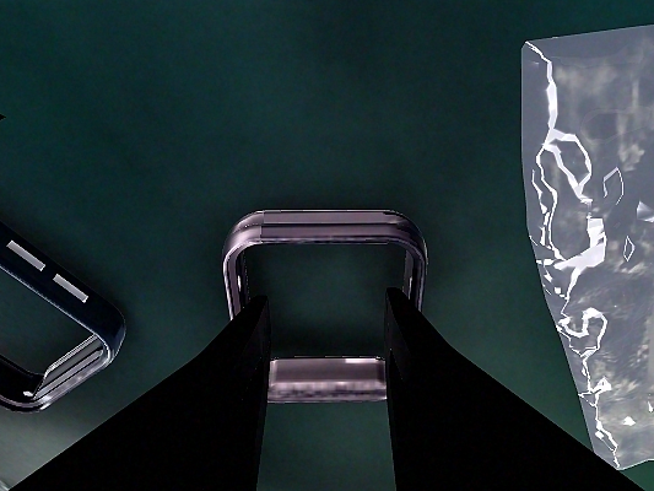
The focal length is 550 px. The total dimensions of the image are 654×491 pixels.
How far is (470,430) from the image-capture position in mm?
69

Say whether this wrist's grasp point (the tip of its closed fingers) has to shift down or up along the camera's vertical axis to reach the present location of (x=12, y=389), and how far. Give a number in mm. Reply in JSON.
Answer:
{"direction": "down", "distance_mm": 21}

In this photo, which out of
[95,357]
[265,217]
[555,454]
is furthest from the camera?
[95,357]

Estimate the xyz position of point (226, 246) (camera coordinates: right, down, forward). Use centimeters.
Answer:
(-2.0, 0.0, 11.0)

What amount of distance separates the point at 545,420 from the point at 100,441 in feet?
0.188

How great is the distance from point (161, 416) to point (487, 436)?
44mm

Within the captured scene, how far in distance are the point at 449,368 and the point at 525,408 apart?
0.014 m

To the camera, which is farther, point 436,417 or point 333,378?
point 333,378

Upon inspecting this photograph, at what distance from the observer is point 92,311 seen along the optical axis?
5.01 inches

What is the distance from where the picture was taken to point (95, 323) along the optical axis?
12.6cm

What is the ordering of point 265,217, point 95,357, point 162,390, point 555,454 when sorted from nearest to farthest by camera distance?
point 555,454, point 162,390, point 265,217, point 95,357

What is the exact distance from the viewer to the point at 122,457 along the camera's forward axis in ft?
0.224

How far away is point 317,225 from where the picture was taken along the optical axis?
0.357 ft

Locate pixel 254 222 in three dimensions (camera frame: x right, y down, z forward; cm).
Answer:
(-1.5, -0.5, 11.2)

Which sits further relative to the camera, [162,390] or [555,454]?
[162,390]

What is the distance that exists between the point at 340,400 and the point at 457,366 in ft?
0.178

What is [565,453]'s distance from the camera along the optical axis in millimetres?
64

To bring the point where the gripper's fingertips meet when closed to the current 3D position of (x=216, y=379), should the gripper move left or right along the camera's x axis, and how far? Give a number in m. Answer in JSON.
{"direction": "left", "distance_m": 0.017}

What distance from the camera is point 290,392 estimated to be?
134 mm

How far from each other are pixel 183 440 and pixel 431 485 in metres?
0.055

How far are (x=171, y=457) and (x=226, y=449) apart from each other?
0.047 metres

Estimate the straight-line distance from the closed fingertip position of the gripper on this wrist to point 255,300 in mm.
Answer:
18

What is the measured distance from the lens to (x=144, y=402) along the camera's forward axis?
0.266 ft

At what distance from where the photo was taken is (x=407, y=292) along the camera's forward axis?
0.125 metres

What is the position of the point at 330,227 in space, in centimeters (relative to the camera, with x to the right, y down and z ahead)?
(0.1, -0.3, 10.8)

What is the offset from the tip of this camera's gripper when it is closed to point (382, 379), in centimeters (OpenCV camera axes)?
(1.4, 1.7, 0.4)
